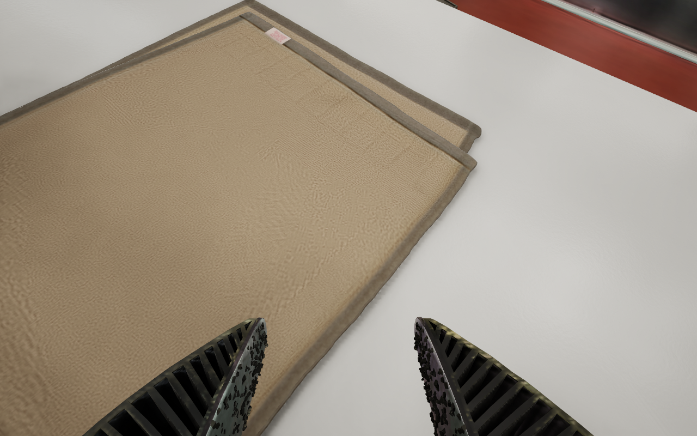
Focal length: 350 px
1. am i left of point <417, 423>
Reply YES or NO.
YES
2. how far sideways is point <60, 209> from the tool tip
Spell it out.
Left: eight inches
3. What advance is still needed to bring the fingertips level with point <196, 40>? Spell it out.
Fourteen inches
4. Compute the depth of point <60, 209> in camera coordinates. Spell it out.
Ten inches
5. Which way is point <196, 40> from the fingertips, left or right, and how far? Spell it out.
Left: six inches
